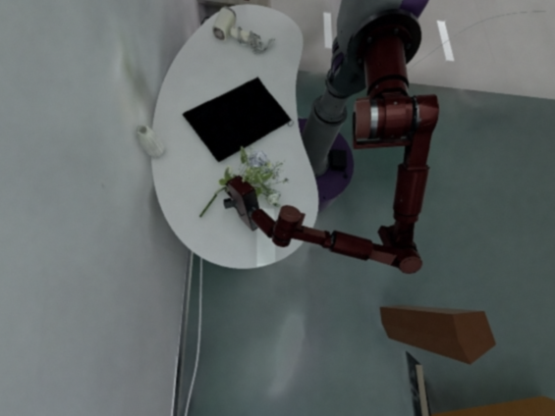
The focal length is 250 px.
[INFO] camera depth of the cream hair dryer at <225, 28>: 109.6 centimetres.
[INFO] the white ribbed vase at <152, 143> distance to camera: 86.5 centimetres.
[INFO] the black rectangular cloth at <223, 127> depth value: 100.1 centimetres.
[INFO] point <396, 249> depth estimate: 68.6 centimetres.
